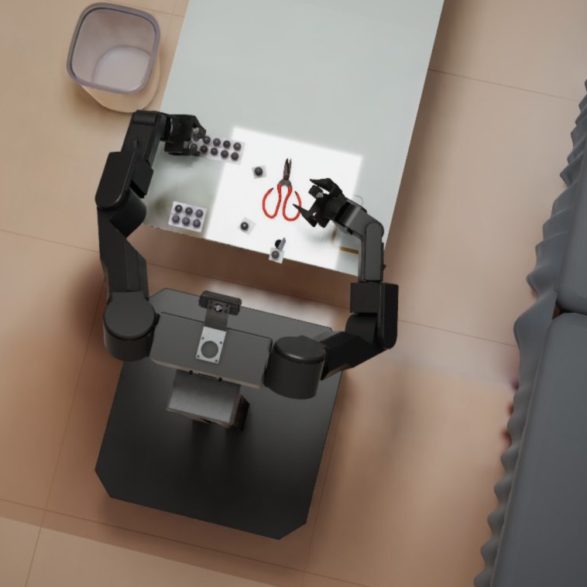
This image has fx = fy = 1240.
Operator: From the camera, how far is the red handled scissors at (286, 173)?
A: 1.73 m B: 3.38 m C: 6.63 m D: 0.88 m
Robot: B
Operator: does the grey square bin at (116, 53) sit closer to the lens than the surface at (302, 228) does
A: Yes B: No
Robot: B
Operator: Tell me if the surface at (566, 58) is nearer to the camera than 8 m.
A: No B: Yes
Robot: B
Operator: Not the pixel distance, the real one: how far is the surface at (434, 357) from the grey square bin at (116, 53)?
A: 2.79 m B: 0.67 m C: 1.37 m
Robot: C
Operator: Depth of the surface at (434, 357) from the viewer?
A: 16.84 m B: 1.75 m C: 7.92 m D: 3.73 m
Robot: D
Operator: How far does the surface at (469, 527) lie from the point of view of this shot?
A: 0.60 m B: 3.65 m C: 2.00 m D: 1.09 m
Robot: B
